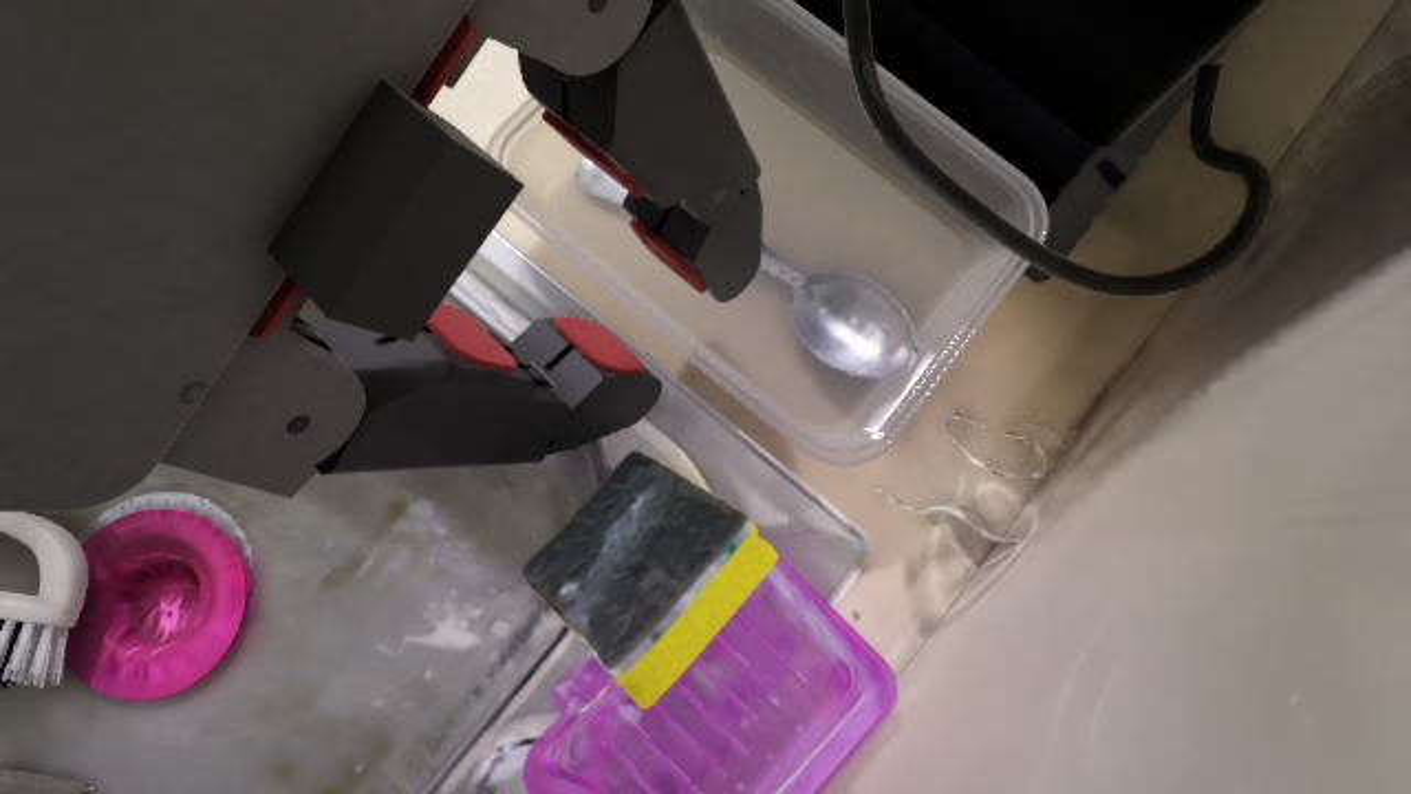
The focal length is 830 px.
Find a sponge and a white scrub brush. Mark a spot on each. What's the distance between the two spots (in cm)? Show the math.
Sponge: at (658, 559), depth ≈ 29.1 cm
White scrub brush: at (34, 642), depth ≈ 45.4 cm
Difference in the image plane ≈ 35.9 cm
Depth difference = 45.4 − 29.1 = 16.3 cm
Distance = √(difference in the image plane² + depth difference²) = √(35.9² + 16.3²) = 39.4 cm
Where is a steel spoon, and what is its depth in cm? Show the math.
Pixel: (852, 338)
Edge pixels: (824, 361), (842, 271)
Size in pixels = √((842 − 824)² + (361 − 271)²) = 92 px
Physical size ≈ 4.3 cm
Distance from the camera = focal length × physical size ÷ size in pixels = 830 × 4.3 ÷ 92 = 38.8 cm
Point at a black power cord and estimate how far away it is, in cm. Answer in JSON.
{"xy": [1204, 153], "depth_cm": 36.2}
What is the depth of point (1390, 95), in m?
0.336
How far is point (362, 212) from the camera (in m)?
0.152
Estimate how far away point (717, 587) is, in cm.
27.7
